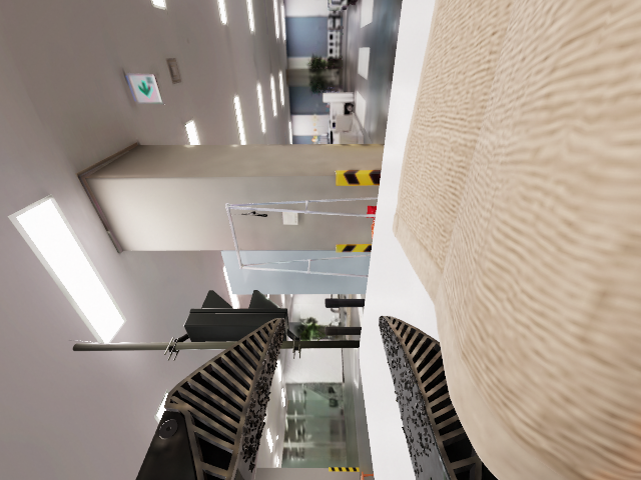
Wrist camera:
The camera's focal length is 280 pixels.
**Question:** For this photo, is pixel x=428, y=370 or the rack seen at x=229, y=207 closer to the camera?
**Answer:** pixel x=428, y=370

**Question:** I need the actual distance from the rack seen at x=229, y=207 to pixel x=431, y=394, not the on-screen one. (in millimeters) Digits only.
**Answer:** 1967

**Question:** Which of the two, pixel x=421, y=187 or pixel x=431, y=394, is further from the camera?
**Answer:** pixel x=421, y=187

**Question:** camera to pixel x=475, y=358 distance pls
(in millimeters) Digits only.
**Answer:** 64

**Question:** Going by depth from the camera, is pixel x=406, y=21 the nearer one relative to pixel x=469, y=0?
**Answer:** no

